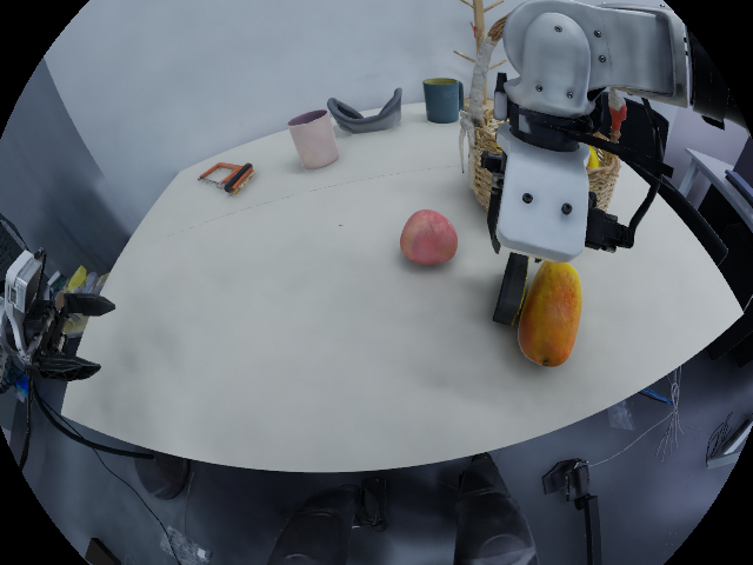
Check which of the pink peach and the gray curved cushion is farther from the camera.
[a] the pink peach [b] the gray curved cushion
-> [b]
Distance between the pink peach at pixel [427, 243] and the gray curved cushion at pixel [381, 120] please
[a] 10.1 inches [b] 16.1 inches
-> [b]
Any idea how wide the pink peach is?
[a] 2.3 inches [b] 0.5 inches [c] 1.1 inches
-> [a]
